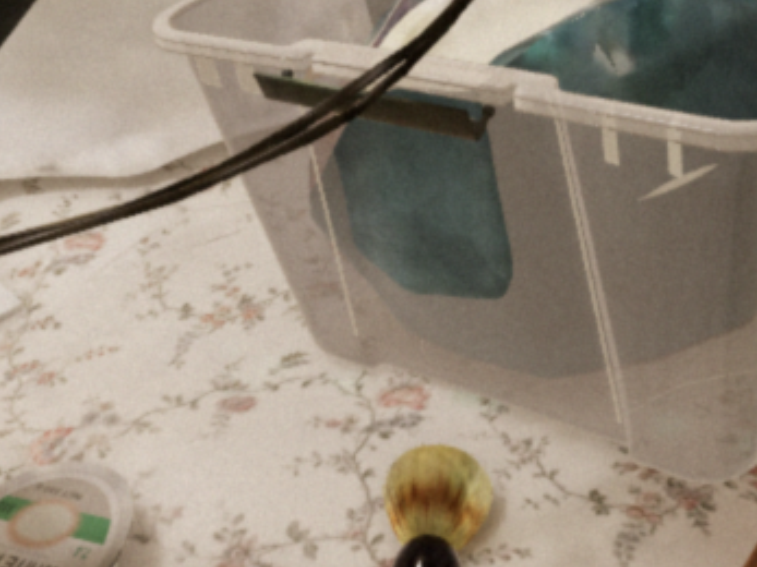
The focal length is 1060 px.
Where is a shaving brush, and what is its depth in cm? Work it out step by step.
Location: (433, 526)
Edge pixels: (388, 523), (483, 523)
Size in pixels = 483 - 388 = 95 px
Actual size: about 5.3 cm
Depth = focal length * actual size / size in pixels = 1060 * 5.3 / 95 = 59.1 cm
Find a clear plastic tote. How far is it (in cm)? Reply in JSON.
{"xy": [640, 326], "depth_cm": 54.5}
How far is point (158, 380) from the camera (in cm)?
74.1
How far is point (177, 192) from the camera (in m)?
0.431
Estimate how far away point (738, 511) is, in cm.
59.7
